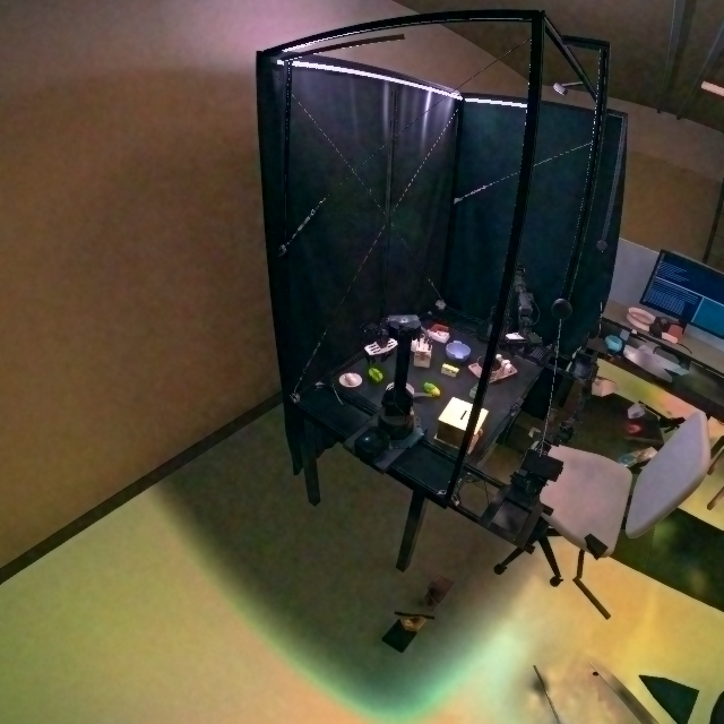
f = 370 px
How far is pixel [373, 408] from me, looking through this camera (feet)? 4.9 ft
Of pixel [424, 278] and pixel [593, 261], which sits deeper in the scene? pixel [424, 278]
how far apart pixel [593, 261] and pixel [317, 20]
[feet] 6.6 ft
